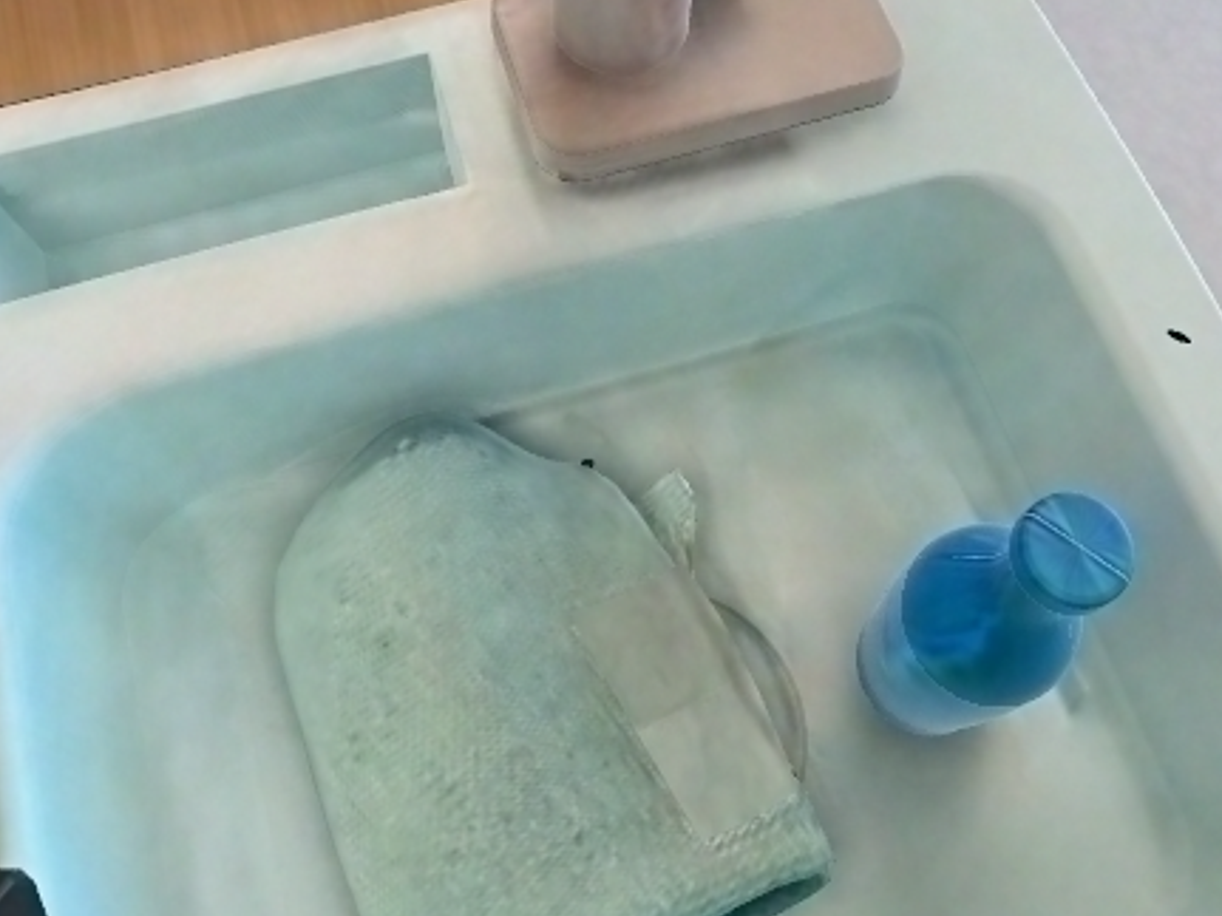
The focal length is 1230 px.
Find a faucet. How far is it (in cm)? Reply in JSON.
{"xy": [747, 72], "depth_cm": 25.5}
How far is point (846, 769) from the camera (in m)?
0.261
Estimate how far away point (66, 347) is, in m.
0.225
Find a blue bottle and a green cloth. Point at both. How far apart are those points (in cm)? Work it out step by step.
Blue bottle: at (971, 653), depth ≈ 20.7 cm
Green cloth: at (511, 872), depth ≈ 23.6 cm
Difference in the image plane ≈ 9.7 cm
Depth difference = 23.6 - 20.7 = 2.9 cm
Total distance = √(difference in the image plane² + depth difference²) = √(9.7² + 2.9²) = 10.1 cm
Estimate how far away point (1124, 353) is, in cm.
24.6
